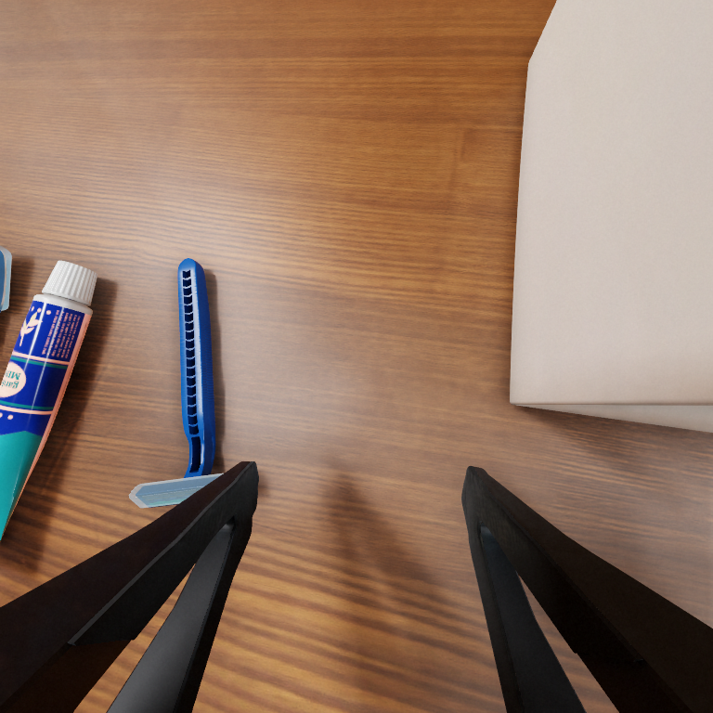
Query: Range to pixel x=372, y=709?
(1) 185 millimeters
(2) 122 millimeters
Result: (2) 122 millimeters
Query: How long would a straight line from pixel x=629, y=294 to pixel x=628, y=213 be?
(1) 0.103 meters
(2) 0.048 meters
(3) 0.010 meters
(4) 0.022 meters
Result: (4) 0.022 meters
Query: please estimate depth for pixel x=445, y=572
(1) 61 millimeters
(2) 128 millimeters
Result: (2) 128 millimeters
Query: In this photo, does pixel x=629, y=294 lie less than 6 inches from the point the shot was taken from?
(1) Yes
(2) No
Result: (1) Yes
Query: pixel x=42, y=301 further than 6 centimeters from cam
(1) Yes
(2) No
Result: (1) Yes
